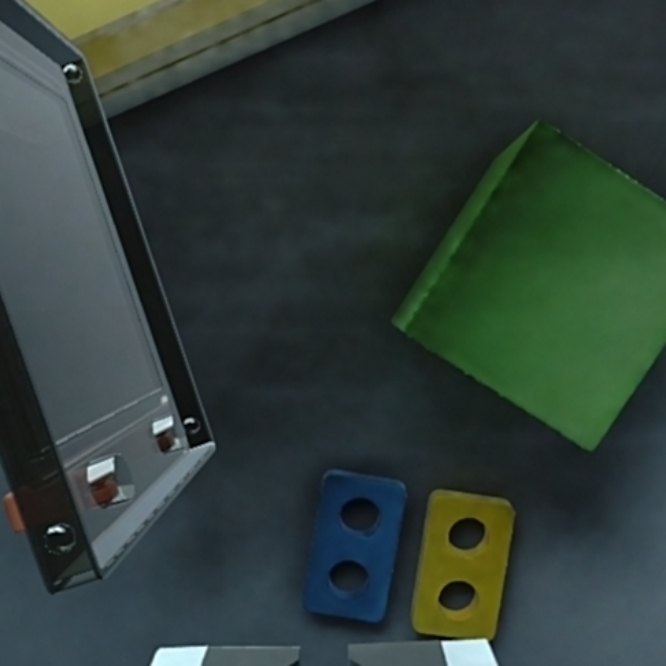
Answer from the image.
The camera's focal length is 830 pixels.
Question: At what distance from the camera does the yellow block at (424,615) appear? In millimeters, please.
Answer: 255

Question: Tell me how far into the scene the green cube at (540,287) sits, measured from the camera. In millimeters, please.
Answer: 196

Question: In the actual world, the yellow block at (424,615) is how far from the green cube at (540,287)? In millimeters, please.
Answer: 117

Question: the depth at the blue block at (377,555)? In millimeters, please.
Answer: 255

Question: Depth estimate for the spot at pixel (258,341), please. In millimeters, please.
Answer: 260

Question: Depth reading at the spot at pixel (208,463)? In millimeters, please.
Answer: 263

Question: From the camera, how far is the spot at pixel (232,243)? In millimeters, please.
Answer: 259

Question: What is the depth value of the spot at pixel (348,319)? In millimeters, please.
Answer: 259

